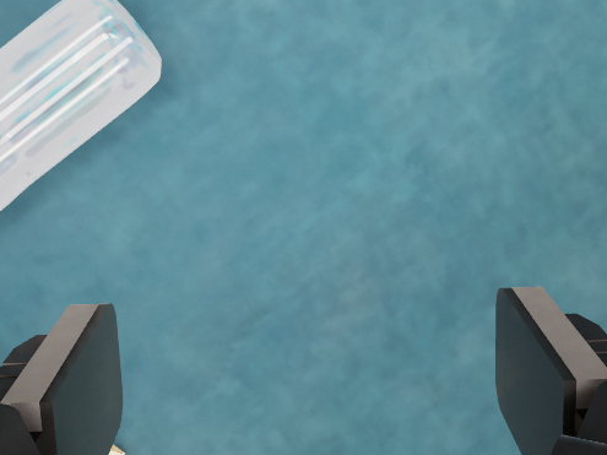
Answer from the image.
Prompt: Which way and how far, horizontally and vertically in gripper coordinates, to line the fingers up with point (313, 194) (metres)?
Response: In gripper coordinates, pointing the fingers straight at point (313, 194) calls for a shift of 0.006 metres to the right and 0.041 metres down.

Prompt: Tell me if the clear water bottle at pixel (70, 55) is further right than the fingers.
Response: no

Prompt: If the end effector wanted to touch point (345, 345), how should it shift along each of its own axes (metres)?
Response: The gripper should go 0.021 metres to the right, 0.117 metres down and 0.264 metres forward.

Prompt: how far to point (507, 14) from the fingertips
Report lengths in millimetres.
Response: The gap is 292 millimetres.

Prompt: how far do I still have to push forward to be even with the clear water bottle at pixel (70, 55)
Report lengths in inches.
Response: 8.3 inches from the fingertips.

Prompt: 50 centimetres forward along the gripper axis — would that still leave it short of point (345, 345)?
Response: no

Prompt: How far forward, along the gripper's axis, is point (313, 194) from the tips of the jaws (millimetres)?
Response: 266 millimetres more.

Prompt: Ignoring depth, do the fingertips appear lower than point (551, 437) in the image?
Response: No.

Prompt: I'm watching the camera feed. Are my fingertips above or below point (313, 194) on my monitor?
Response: In the photo, the fingertips are below point (313, 194).

